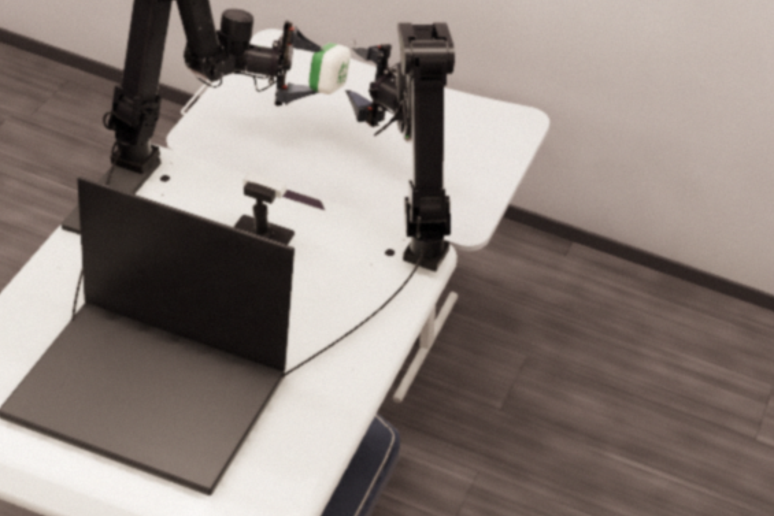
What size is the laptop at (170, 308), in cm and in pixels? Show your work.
Real size ≈ 40.9 cm
Edges: (117, 462), (202, 216)
Size in pixels = √((202 − 117)² + (462 − 216)²) = 260 px
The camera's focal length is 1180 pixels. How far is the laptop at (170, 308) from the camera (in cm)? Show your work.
Distance = focal length × real size / size in pixels = 1180 × 40.9 / 260 = 185.6 cm
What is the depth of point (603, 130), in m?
3.013
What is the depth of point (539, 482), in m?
2.811
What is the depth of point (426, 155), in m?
2.070
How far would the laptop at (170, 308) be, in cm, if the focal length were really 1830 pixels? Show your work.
Distance = focal length × real size / size in pixels = 1830 × 40.9 / 260 = 287.9 cm
